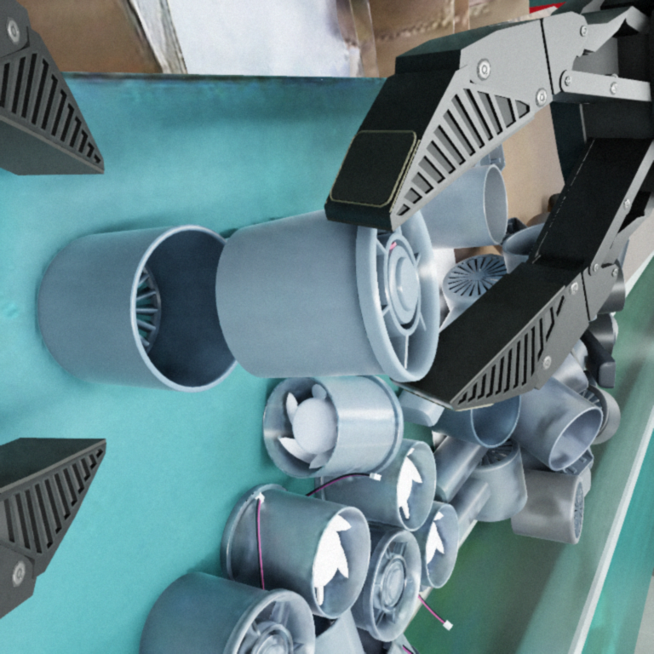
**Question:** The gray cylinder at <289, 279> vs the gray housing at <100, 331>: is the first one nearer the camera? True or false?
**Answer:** True

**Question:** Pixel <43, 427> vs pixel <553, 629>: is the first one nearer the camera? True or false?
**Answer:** True

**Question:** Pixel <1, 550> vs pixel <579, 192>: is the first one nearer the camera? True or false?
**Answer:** True

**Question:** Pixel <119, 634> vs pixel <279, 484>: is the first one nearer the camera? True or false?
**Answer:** True

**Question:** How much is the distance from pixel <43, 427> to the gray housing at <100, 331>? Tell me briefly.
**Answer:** approx 0.053 meters

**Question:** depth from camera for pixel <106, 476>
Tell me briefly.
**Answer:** The camera is 0.264 meters from pixel <106, 476>.

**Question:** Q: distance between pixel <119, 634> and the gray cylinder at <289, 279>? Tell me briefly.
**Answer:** It comes to 0.185 meters.

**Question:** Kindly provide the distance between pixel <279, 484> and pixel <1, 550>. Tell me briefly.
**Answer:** Just about 0.229 meters.

